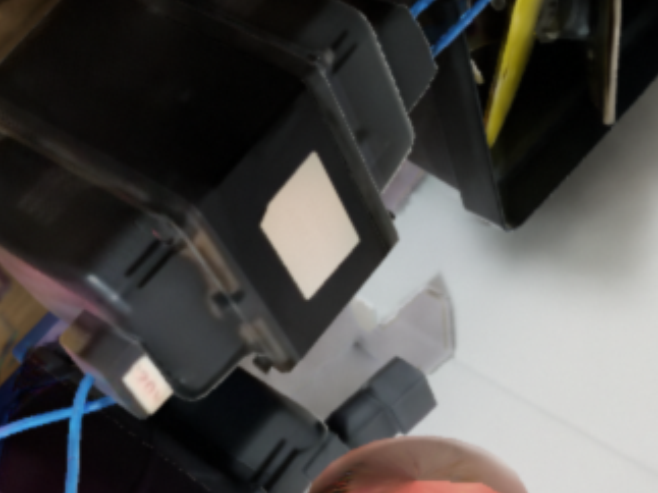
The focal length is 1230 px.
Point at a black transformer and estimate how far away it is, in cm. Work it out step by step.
Pixel: (176, 135)
Opposite edges: (48, 310), (335, 0)
Size in the image = sqrt((335 - 48)^2 + (310 - 0)^2) = 422 px
Physical size ≈ 14.3 cm
Depth = focal length * physical size / size in the image = 1230 * 14.3 / 422 = 41.7 cm
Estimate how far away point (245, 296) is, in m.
0.41
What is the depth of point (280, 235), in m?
0.40
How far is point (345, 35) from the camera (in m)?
0.40
